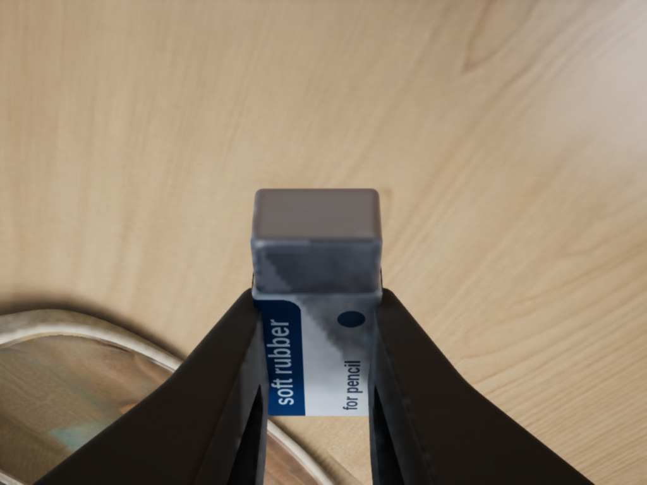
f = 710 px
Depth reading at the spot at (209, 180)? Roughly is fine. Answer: 17cm.
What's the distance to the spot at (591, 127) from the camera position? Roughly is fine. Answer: 15cm.
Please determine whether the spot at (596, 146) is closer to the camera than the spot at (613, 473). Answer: Yep.
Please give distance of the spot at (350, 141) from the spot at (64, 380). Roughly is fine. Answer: 15cm.
